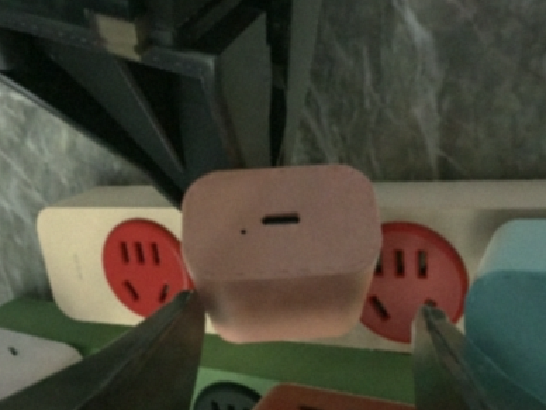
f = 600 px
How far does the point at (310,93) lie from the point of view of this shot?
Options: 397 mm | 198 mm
198 mm
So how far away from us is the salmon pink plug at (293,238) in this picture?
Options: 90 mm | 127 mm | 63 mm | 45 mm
127 mm
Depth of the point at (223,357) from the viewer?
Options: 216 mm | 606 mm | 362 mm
216 mm
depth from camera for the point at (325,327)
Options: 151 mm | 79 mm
151 mm
